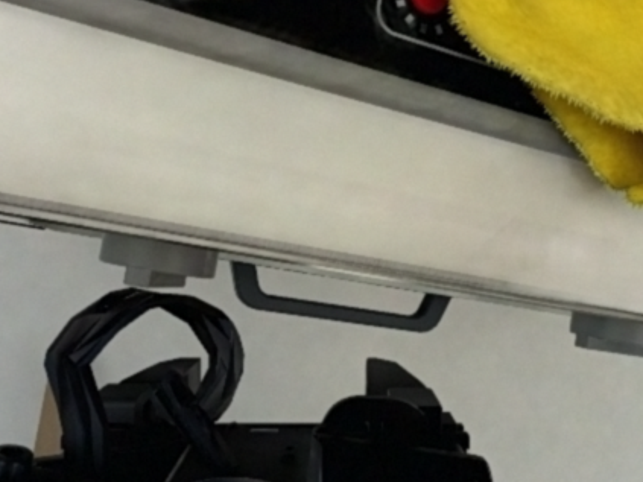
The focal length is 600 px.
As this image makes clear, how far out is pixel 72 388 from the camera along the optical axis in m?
0.08

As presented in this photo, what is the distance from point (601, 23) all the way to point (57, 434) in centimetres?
61.8

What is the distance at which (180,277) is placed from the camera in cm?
20.3

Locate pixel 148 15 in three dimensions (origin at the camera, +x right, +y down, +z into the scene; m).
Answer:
(-0.043, -0.056, 0.149)

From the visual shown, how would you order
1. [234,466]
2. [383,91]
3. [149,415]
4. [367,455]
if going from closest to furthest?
[234,466], [367,455], [149,415], [383,91]

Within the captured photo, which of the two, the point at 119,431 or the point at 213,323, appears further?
the point at 119,431

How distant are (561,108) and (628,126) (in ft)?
0.08

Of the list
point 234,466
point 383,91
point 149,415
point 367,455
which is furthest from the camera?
point 383,91

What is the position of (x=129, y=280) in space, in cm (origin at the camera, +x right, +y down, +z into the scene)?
(-5.6, 1.2, 17.6)

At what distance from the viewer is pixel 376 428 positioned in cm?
14.7

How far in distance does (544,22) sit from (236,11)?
86 millimetres

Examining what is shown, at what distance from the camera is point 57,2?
0.14 m

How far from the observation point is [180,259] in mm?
179

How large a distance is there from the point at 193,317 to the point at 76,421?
24 mm

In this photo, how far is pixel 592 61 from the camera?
0.17 metres

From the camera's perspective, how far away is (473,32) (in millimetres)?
164

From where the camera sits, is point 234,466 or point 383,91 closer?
point 234,466

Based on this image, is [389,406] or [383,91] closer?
[389,406]

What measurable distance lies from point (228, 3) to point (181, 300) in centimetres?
9.6

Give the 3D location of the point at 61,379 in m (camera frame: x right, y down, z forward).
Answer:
(-0.034, 0.018, 0.079)

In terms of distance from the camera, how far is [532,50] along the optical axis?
16.2 cm

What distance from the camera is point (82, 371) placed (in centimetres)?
7.9
